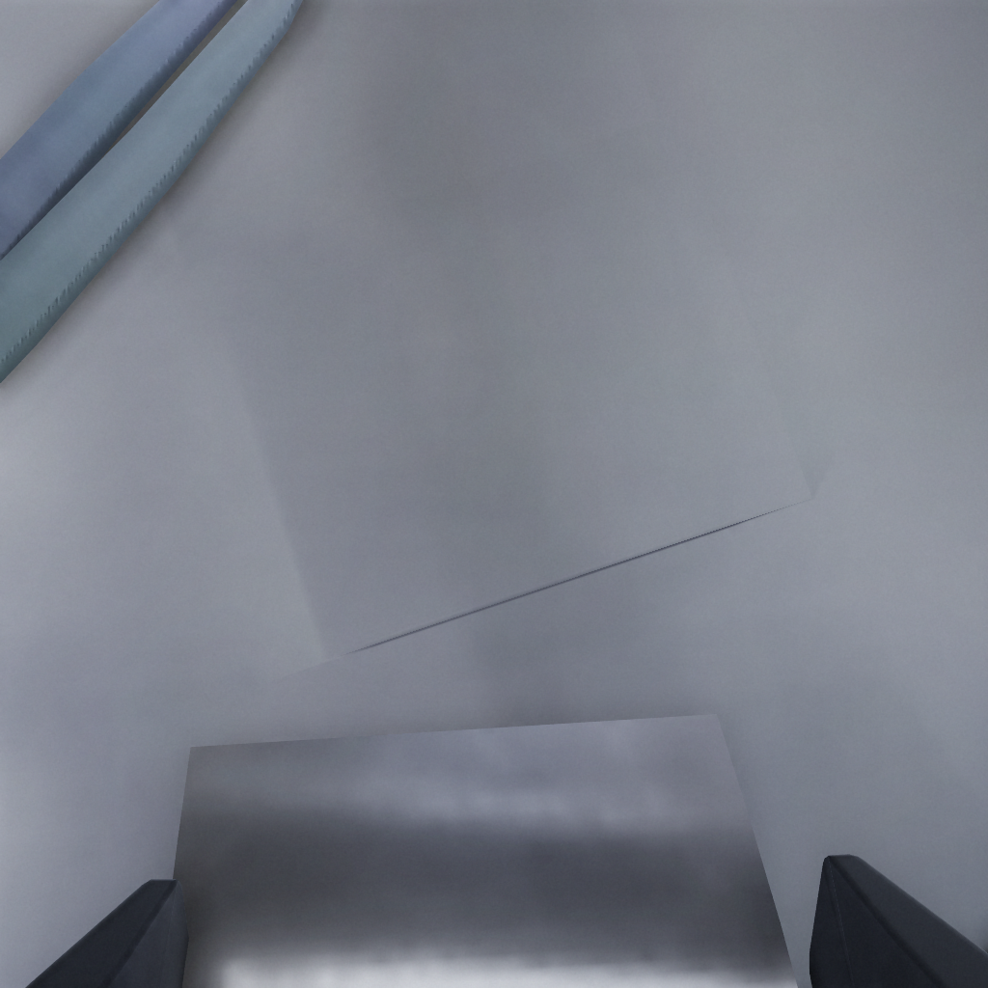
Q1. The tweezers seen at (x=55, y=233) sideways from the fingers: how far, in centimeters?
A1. Left 6.0 cm.

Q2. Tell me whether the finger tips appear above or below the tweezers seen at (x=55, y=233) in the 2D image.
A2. Below.

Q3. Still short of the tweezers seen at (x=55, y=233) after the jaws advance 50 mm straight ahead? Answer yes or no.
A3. Yes.

